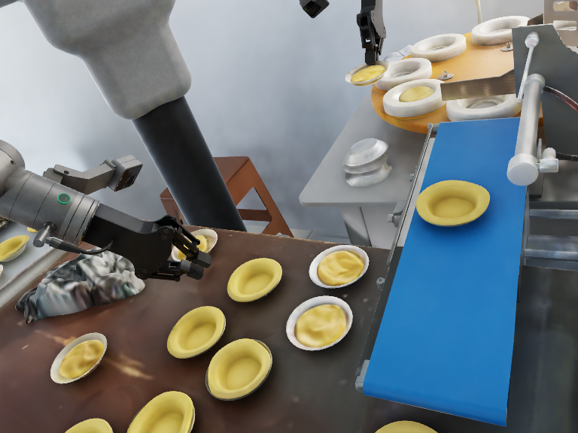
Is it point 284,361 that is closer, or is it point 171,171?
point 284,361

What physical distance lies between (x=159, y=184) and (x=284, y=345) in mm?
1801

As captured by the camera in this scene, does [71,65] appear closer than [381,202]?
No

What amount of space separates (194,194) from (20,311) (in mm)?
455

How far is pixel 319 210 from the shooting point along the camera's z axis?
1956mm

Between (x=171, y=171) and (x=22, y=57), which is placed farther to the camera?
(x=22, y=57)

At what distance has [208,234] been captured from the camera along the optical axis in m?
0.73

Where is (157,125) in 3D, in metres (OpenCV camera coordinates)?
(-0.280, -0.193, 0.987)

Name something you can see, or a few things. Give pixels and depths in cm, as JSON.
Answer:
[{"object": "filled oval dish", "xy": [357, 78], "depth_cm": 76.3}, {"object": "yellow oval dish", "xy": [254, 279], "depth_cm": 61.9}, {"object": "filled tart mold", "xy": [339, 264], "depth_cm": 57.1}]

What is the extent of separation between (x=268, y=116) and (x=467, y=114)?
3.934ft

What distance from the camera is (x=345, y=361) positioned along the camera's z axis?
47.5cm

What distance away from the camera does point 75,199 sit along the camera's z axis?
1.661 ft

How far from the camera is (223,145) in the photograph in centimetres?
200.2

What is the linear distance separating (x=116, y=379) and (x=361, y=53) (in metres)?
1.21

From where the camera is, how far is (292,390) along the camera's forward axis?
18.37 inches

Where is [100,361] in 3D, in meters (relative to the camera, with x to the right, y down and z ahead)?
(-0.239, 0.184, 0.587)

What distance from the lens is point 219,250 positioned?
70.0 centimetres

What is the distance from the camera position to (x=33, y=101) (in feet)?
5.57
